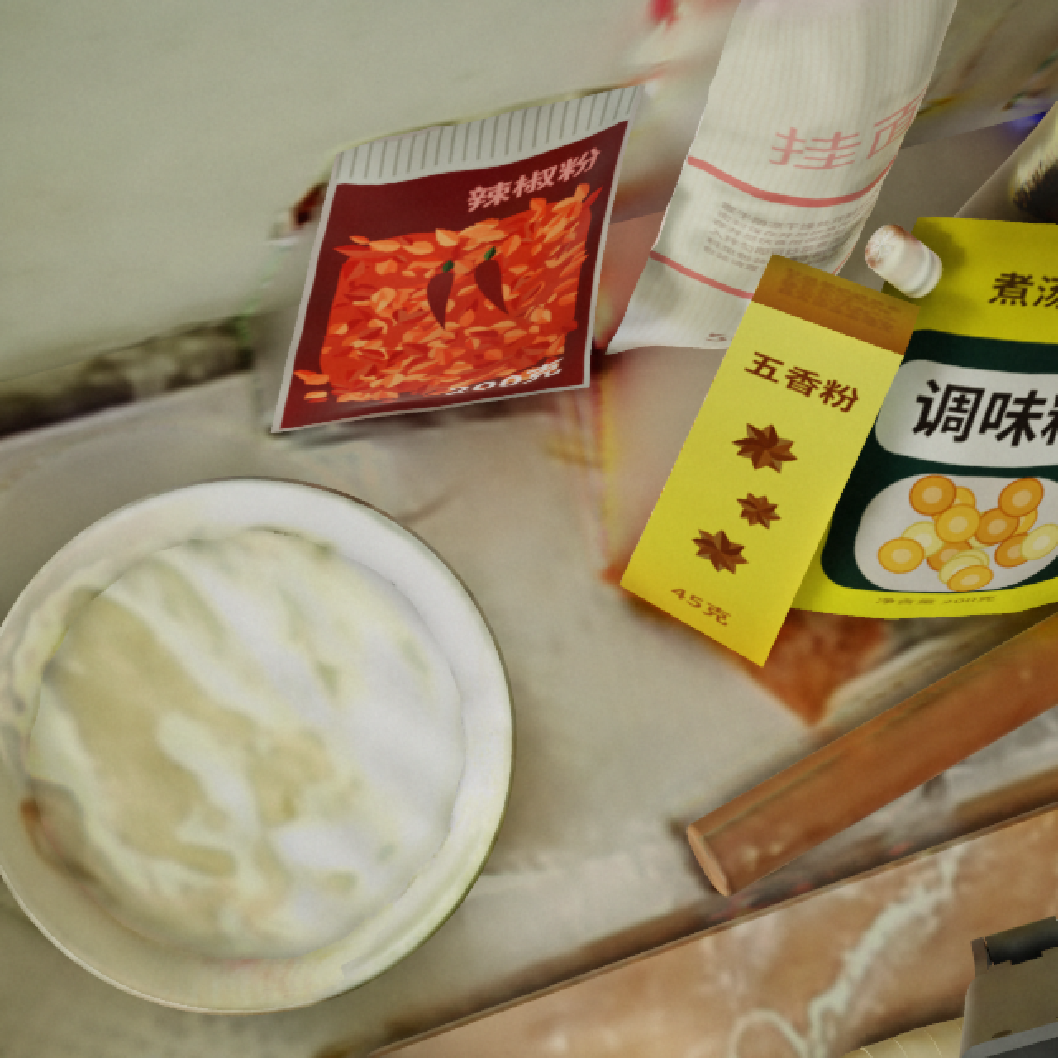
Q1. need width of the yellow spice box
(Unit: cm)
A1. Just about 5.5 cm.

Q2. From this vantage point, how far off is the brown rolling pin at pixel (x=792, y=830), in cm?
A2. Somewhere near 70.9 cm.

